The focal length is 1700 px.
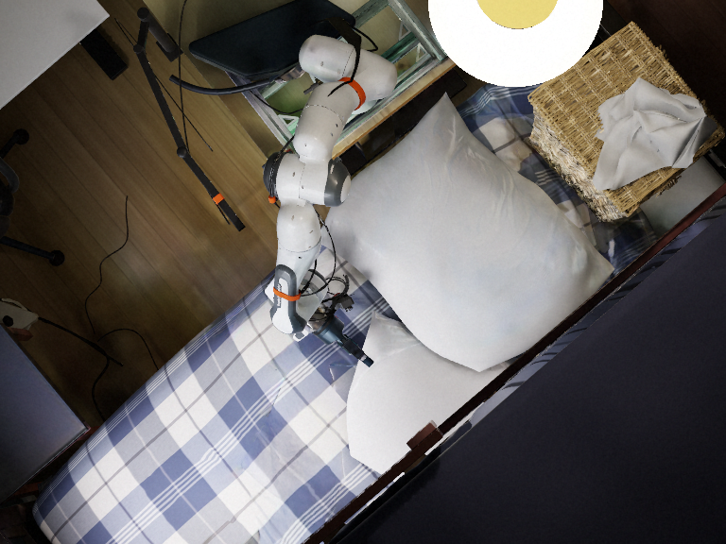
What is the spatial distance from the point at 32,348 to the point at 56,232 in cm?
37.9

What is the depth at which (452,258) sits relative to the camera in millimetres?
4488

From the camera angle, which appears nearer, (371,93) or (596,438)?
(596,438)

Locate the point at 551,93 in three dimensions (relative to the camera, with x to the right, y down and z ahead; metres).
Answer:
(0.460, -0.435, 4.152)

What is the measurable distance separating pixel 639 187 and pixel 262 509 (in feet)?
4.521

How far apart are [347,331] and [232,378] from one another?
346mm

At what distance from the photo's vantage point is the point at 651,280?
12.158 ft

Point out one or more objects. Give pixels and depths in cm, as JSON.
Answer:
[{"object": "black cable", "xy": [200, 91], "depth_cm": 463.6}, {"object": "light grey crumpled cloth", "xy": [646, 129], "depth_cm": 406.8}, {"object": "white pillow", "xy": [505, 248], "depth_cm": 447.1}]

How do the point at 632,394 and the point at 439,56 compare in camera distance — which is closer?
the point at 632,394

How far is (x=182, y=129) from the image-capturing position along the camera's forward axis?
17.872 ft

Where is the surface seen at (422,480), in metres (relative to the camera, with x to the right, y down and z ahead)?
(0.125, 0.442, 3.608)

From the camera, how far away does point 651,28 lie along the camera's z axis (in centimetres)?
539.9

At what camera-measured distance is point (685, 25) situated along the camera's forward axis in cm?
539.4

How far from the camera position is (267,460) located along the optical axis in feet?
15.310

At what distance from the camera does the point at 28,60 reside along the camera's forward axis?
474.0 centimetres

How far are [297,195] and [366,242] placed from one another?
0.443m

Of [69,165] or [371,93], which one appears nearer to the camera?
[371,93]

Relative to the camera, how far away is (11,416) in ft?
15.496
